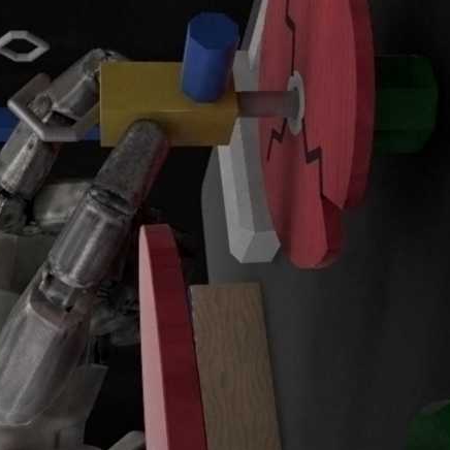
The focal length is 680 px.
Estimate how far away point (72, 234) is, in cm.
22.8
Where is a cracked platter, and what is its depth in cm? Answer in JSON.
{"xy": [321, 156], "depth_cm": 22.5}
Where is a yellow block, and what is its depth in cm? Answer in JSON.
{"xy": [205, 124], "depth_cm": 24.2}
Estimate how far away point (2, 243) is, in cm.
27.4
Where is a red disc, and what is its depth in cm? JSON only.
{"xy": [181, 416], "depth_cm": 10.3}
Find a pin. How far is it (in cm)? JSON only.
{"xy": [219, 52], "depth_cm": 21.4}
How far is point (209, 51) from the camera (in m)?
0.21
